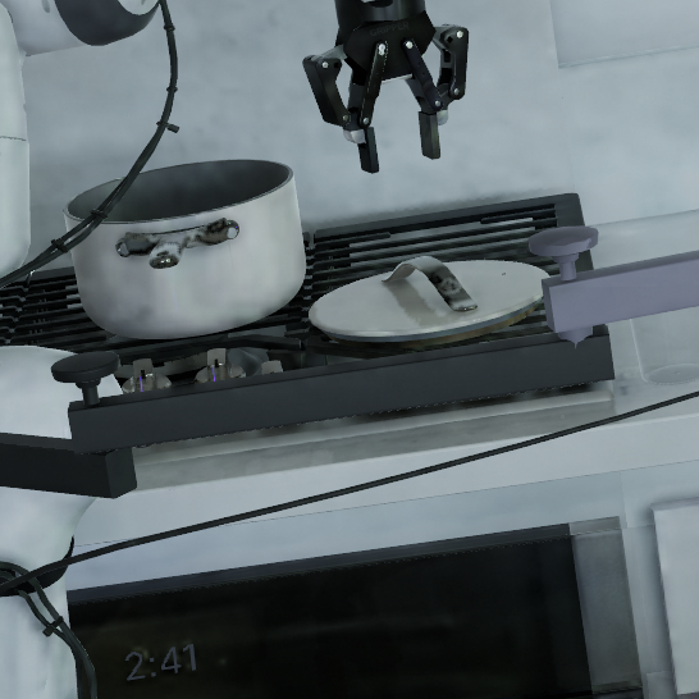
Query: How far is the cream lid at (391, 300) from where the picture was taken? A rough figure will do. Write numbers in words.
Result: three hundred six centimetres
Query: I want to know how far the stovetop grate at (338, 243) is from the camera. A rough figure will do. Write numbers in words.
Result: three hundred thirty-six centimetres
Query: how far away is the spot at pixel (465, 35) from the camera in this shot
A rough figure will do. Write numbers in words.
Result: three hundred two centimetres
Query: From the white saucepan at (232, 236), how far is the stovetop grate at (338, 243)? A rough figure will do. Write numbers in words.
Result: thirty-one centimetres
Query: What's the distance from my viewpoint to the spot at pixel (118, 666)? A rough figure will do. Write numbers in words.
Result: two hundred ninety-three centimetres
